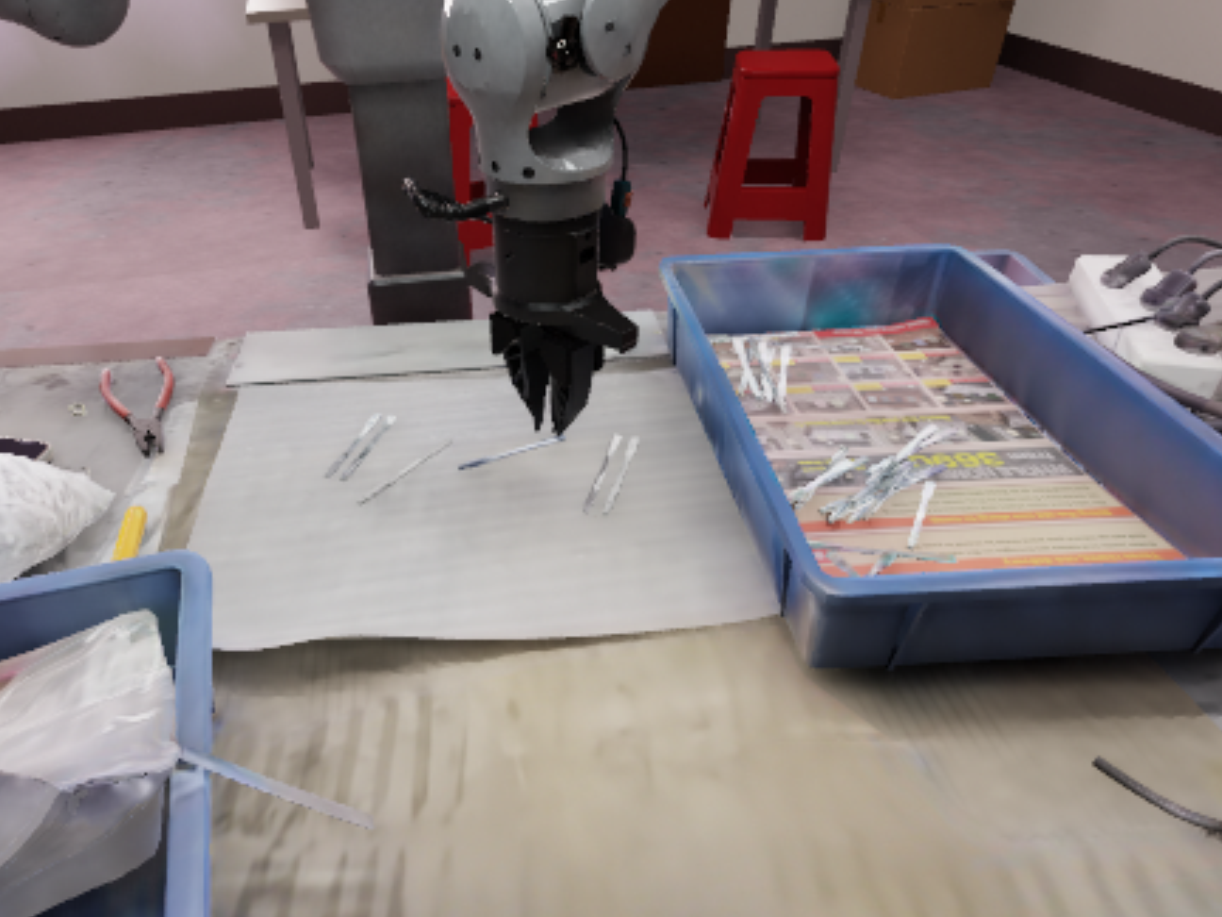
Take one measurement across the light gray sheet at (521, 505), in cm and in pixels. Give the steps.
Actual size ≈ 39.3 cm
Opposite edges: (195, 521), (732, 496)
Size in pixels = sqrt((732 - 195)^2 + (521 - 496)^2) = 538 px
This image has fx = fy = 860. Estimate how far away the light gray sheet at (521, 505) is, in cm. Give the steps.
Depth = focal length * actual size / size in pixels = 860 * 39.3 / 538 = 62.8 cm
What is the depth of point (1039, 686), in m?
0.486
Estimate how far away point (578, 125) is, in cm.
53.0
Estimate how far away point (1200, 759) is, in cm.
44.5
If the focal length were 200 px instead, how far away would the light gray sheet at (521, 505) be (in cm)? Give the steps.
Depth = focal length * actual size / size in pixels = 200 * 39.3 / 538 = 14.6 cm
